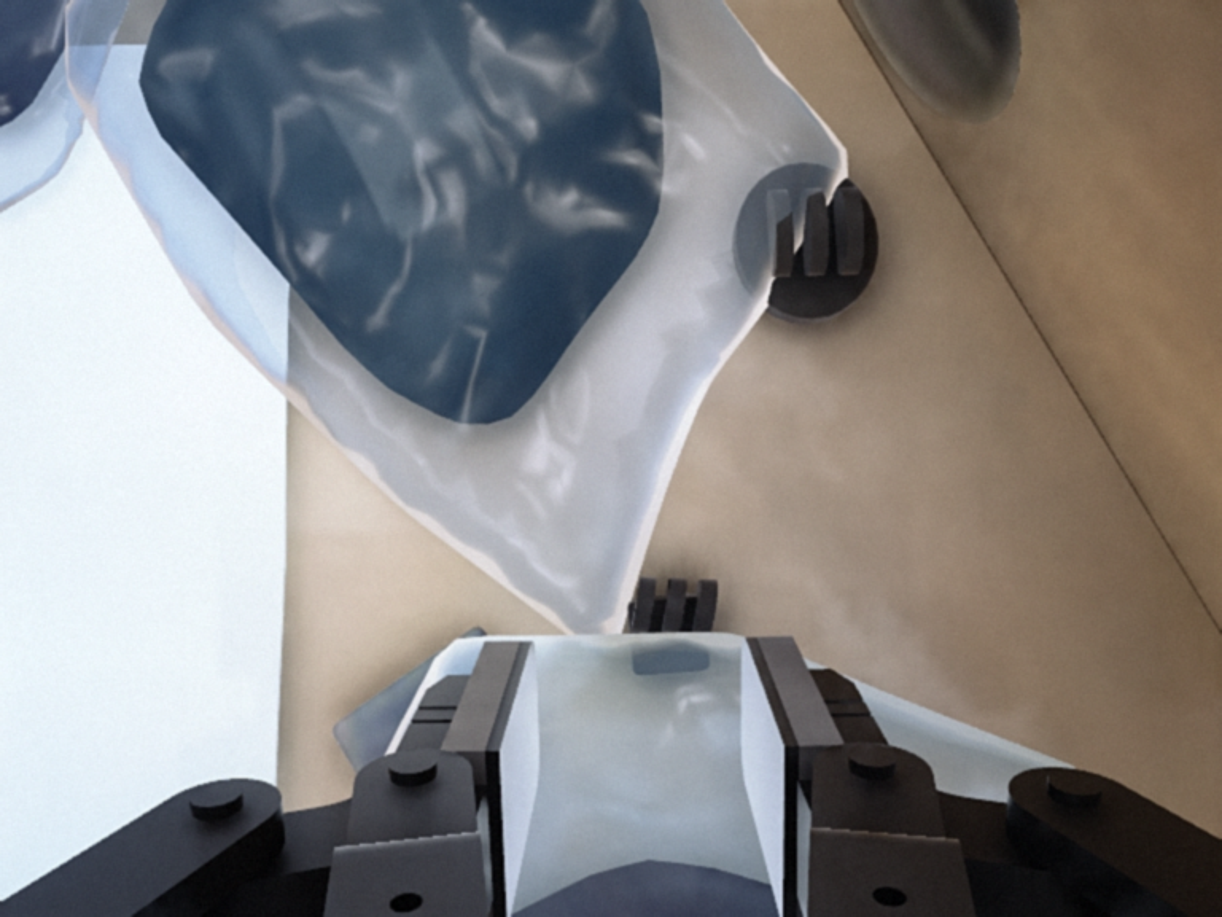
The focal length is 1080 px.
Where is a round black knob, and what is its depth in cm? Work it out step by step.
Position in the image: (832, 284)
Edges: (816, 323), (833, 191)
Apparent span = √((833 - 816)² + (323 - 191)²) = 133 px
Actual span ≈ 2.3 cm
Distance = focal length · actual span / apparent span = 1080 · 2.3 / 133 = 18.7 cm
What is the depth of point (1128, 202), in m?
0.153
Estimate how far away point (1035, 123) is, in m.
0.165
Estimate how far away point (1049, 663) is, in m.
0.201
